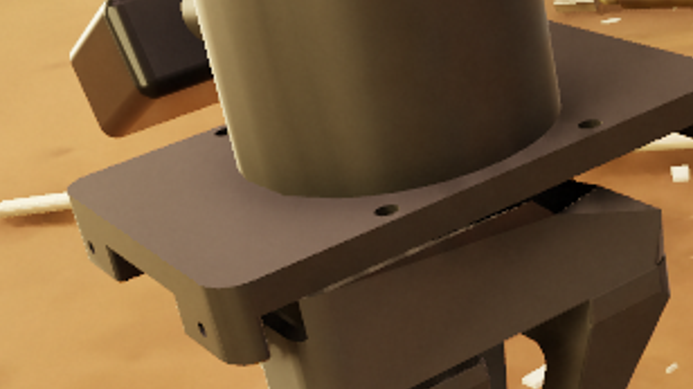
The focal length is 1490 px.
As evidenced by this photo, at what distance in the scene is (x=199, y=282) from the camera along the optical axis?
0.22 m

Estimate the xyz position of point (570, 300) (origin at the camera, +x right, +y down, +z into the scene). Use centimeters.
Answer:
(3.7, 1.8, 24.5)

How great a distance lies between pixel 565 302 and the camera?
0.24 m

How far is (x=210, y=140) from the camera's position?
27.4 centimetres

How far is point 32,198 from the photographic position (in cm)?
72.1

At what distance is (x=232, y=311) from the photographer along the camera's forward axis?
217mm

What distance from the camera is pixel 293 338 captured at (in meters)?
0.23

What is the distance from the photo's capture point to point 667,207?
0.59 m

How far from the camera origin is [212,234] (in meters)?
0.23

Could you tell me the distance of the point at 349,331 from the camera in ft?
0.74
